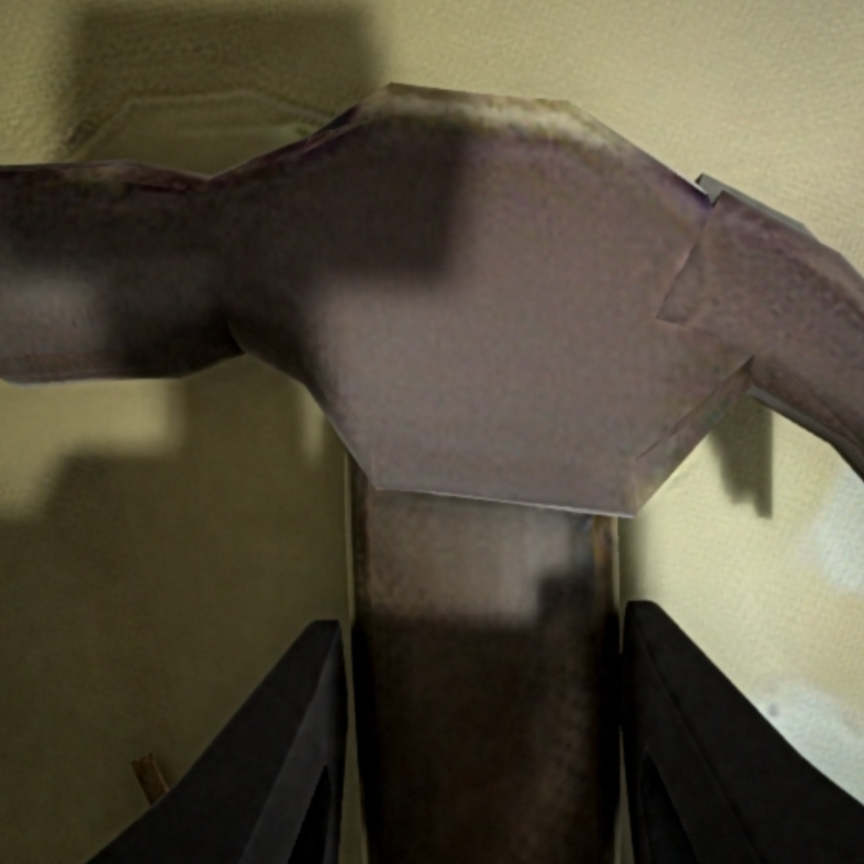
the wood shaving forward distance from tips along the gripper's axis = 2 centimeters
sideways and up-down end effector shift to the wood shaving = 5 centimeters left; 5 centimeters down
